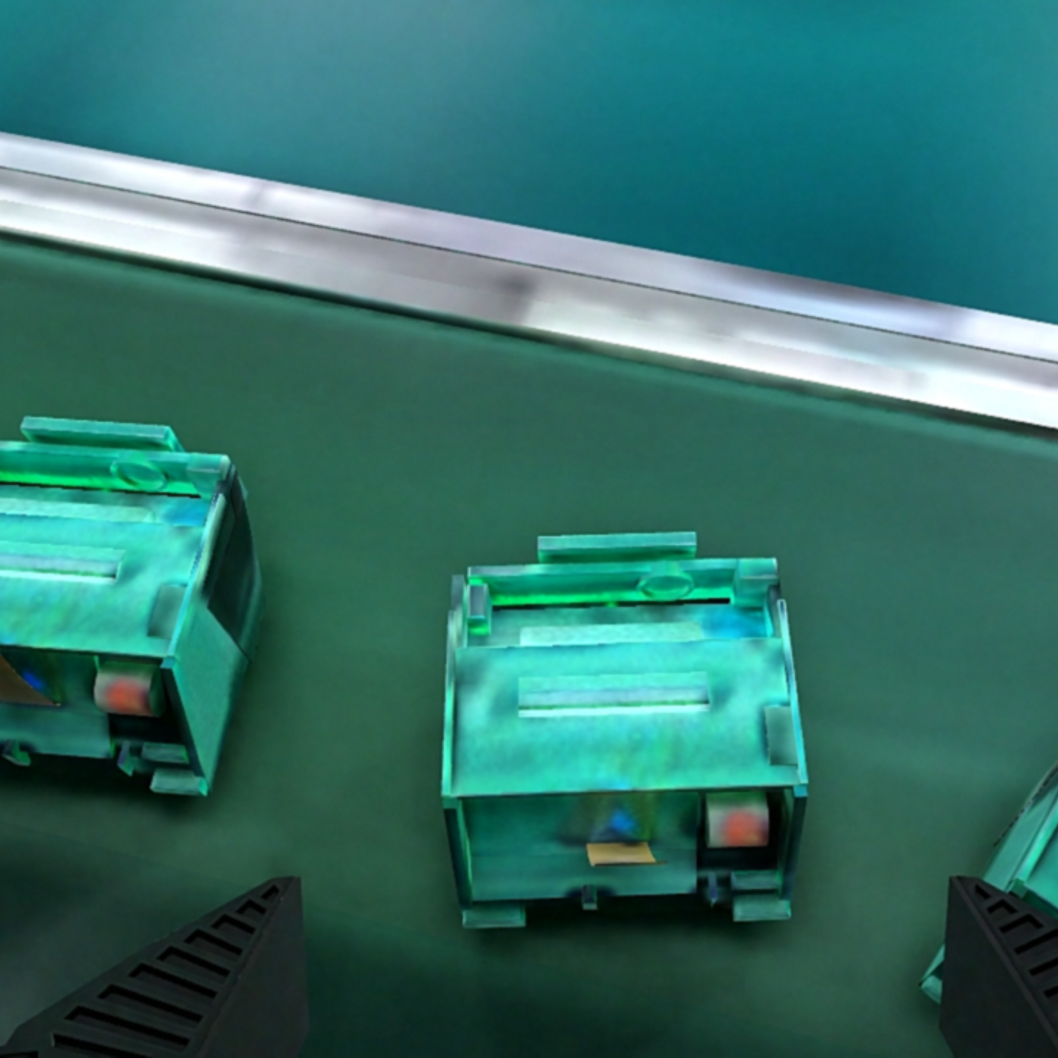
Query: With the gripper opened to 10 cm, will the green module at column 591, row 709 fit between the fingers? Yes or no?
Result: Yes.
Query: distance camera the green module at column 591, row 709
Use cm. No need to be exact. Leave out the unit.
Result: 22
